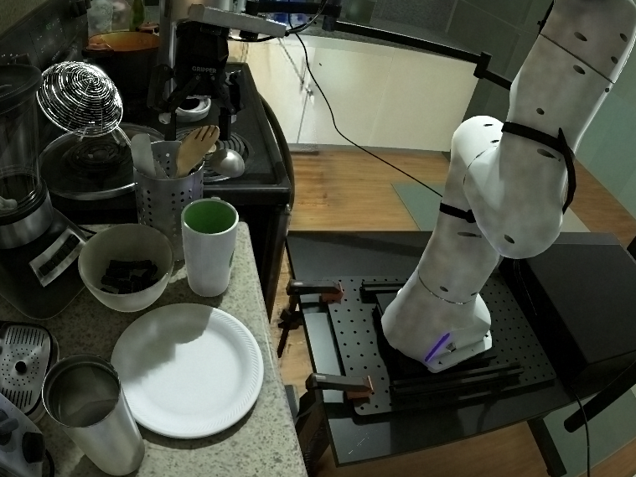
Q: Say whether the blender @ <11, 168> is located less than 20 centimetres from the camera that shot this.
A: No.
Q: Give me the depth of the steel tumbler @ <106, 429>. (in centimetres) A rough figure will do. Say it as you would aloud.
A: Thirty-three centimetres.
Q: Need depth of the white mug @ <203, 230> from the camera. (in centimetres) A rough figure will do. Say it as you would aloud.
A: Sixty-seven centimetres.
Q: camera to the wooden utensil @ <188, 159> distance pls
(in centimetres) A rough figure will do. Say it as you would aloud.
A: Fifty-nine centimetres.
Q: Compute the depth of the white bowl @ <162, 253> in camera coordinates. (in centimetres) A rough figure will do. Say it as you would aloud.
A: Sixty-six centimetres.
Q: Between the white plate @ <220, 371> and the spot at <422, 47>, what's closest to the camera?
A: The white plate @ <220, 371>.
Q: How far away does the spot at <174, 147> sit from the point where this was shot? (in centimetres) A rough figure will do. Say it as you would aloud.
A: Sixty-nine centimetres.
